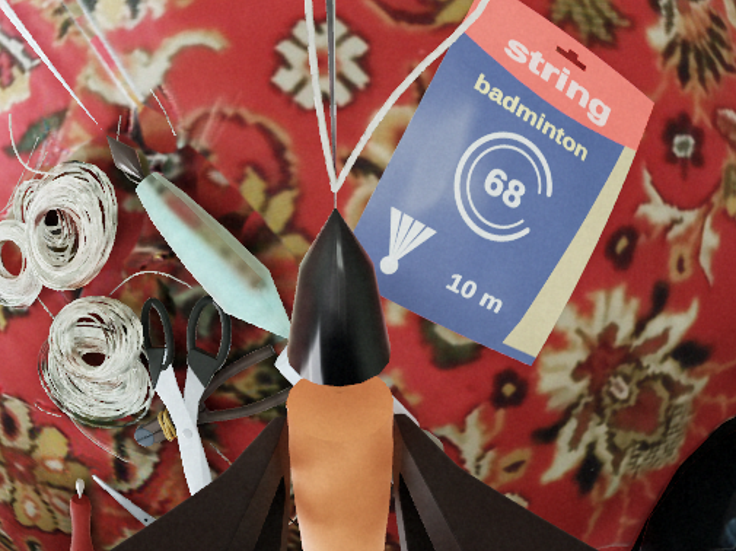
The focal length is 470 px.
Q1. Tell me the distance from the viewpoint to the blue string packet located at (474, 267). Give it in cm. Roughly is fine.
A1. In camera coordinates, the blue string packet located at (474, 267) has a depth of 24 centimeters.

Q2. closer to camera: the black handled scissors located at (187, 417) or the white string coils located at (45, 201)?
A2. Out of the black handled scissors located at (187, 417) and the white string coils located at (45, 201), closest to the camera is the white string coils.

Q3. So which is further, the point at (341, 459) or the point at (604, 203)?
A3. Between the point at (341, 459) and the point at (604, 203), the more distant from the lens is the point at (604, 203).

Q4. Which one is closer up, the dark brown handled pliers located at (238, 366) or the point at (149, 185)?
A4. Of the point at (149, 185) and the dark brown handled pliers located at (238, 366), the one nearer the lens is the point at (149, 185).

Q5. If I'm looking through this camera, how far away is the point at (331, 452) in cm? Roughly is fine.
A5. The point at (331, 452) has a depth from the camera of 8 centimeters.

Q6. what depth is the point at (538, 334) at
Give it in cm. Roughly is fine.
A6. The camera's distance to the point at (538, 334) comes out to 26 centimeters.

